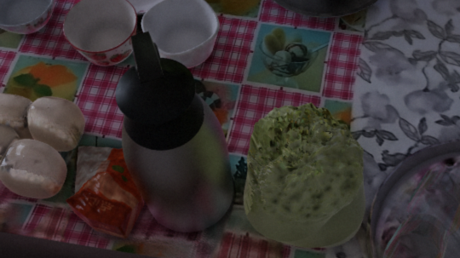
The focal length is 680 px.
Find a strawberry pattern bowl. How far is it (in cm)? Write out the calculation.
Position in the image: (95, 25)
Edges: (63, 29), (136, 29)
Size in pixels = 136 - 63 = 73 px
True size ≈ 11.3 cm
Depth = focal length · true size / size in pixels = 680 · 11.3 / 73 = 105.3 cm
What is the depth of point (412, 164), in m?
0.97
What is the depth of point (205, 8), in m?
1.05
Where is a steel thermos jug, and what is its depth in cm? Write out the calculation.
Position in the image: (197, 154)
Edges: (133, 181), (228, 152)
Size in pixels = √((228 - 133)² + (181 - 152)²) = 99 px
True size ≈ 12.2 cm
Depth = focal length · true size / size in pixels = 680 · 12.2 / 99 = 83.8 cm
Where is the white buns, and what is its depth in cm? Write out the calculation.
Position in the image: (45, 119)
Edges: (42, 97), (42, 198)
Size in pixels = 198 - 97 = 101 px
True size ≈ 14.7 cm
Depth = focal length · true size / size in pixels = 680 · 14.7 / 101 = 99.0 cm
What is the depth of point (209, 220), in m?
0.93
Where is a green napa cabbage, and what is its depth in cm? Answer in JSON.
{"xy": [307, 147], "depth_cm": 75.1}
